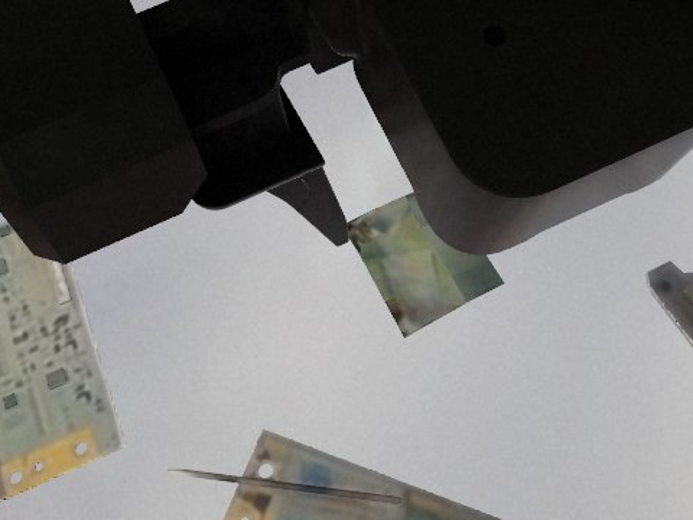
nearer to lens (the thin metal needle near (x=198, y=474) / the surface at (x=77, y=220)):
surface at (x=77, y=220)
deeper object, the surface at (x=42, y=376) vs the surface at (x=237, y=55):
surface at (x=42, y=376)
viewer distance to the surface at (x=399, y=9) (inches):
5.0
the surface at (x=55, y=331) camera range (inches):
11.3
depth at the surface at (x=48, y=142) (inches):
6.1
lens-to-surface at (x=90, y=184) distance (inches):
6.2
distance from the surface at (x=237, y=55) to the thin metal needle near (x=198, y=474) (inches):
5.4
